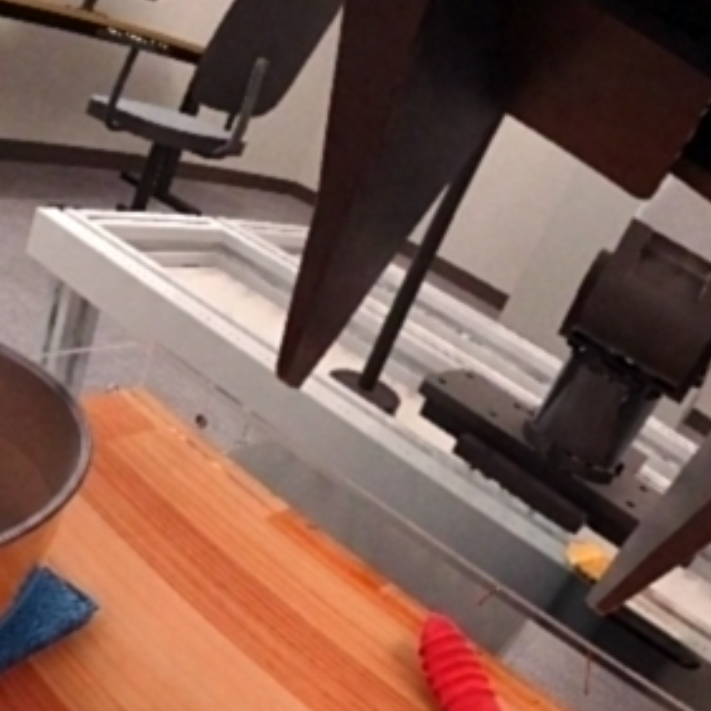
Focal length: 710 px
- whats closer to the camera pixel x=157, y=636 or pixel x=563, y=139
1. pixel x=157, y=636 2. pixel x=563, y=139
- 2
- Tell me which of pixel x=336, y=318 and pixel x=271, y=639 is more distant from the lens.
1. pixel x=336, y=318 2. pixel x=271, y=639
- 2
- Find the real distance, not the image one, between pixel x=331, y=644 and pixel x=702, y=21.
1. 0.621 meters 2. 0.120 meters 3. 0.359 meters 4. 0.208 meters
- 4
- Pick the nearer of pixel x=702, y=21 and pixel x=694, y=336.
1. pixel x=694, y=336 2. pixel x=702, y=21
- 2
